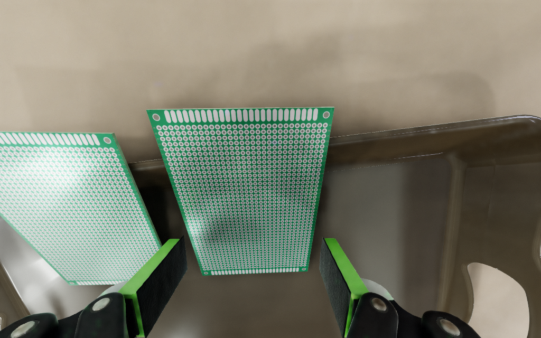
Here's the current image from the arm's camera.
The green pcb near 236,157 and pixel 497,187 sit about 159mm from each other.
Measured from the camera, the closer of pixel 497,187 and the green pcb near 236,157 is the green pcb near 236,157.
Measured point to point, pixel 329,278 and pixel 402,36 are 145mm apart.
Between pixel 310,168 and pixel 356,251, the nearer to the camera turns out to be pixel 310,168.
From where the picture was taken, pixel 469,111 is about 111mm away.
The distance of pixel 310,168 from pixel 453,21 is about 124mm.
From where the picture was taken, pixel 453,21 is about 100mm away.
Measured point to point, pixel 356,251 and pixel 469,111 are 121mm apart.
